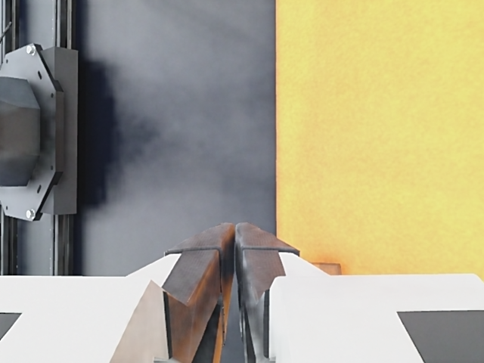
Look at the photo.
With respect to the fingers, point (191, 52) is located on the left.
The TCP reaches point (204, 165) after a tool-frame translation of 0.030 meters left, 0.064 meters down and 0.276 meters forward.
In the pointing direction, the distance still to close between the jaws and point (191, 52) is 0.319 meters.
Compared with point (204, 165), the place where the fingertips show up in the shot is lower.
